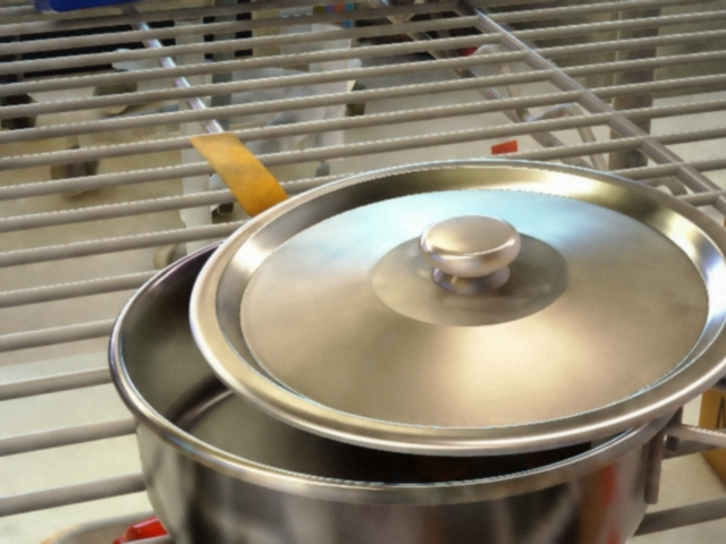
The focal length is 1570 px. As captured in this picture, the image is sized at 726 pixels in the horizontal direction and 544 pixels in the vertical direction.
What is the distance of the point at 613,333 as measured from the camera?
0.847 ft

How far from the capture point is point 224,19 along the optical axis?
2.106 m

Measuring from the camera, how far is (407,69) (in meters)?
0.486

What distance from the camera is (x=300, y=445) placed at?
0.936 ft

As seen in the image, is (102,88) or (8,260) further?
(102,88)

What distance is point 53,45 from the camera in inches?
20.00

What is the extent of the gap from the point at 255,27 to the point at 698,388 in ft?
1.035

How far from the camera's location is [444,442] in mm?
233

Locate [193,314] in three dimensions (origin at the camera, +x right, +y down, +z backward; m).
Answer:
(-0.029, 0.007, -0.270)

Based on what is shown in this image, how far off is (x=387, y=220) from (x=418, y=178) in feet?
0.059

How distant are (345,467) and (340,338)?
0.096ft

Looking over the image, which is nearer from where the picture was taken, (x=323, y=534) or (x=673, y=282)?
(x=323, y=534)

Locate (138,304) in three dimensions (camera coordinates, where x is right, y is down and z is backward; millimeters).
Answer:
(-39, 6, -274)

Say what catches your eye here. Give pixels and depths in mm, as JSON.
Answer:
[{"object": "silver lid", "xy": [313, 313], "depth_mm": 269}]

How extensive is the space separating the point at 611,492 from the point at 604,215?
0.072 meters

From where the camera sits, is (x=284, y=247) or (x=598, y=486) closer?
(x=598, y=486)

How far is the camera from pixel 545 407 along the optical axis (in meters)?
0.244

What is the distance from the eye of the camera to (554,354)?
25.3cm
